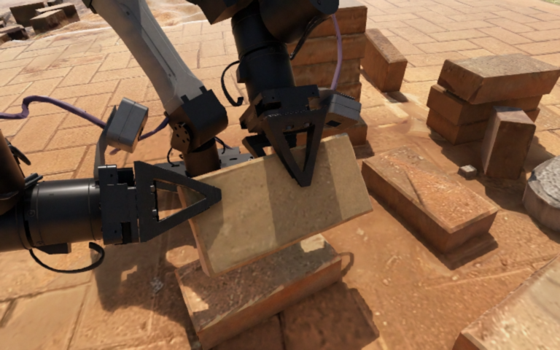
Q1. how far apart the reddish brown brick at (455, 216) and point (549, 163)
Options: 452 mm | 233 mm | 62 mm | 120 mm
A1. 233 mm

Q2. What's the distance from my viewpoint to the reddish brown brick at (455, 216)?
Options: 232 mm | 336 mm | 487 mm | 160 mm
A2. 487 mm

Q3. camera to point (146, 22) distance pls
Options: 240 mm | 504 mm
A3. 504 mm

Q4. How much distance separates the camera from point (279, 26)?
Options: 343 mm | 699 mm
A4. 343 mm

Q5. Which has the larger distance to the camera, point (175, 87) or point (547, 310)?
Options: point (175, 87) | point (547, 310)
A5. point (175, 87)

Q6. Would you say point (445, 197) or point (268, 161) is farther from the camera?
Options: point (445, 197) | point (268, 161)
A6. point (445, 197)

Q7. what depth is point (549, 163) at
Options: 572 mm | 1049 mm
A7. 572 mm

